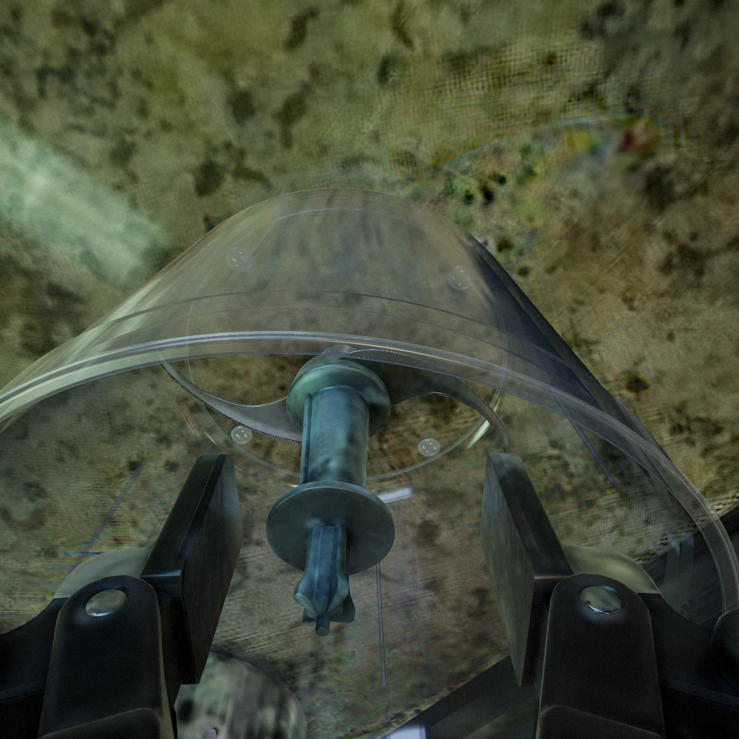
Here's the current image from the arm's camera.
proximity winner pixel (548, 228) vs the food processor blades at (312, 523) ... The food processor blades at (312, 523).
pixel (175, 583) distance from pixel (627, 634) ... 2 in.
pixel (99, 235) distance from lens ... 7 in.
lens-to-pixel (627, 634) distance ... 3 in.
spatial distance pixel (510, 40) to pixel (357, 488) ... 4 in.
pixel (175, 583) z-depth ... 3 in.
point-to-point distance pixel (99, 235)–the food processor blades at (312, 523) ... 4 in.
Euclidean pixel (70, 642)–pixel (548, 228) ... 6 in.
